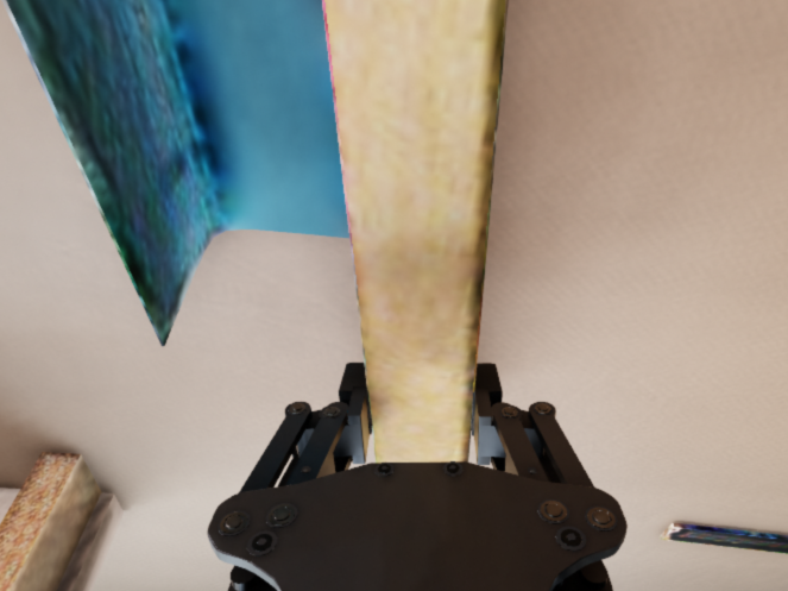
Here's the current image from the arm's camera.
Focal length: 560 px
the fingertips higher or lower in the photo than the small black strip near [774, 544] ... higher
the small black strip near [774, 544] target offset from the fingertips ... 8.5 inches to the right, 7.0 inches down and 3.1 inches forward
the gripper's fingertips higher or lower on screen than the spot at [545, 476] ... higher
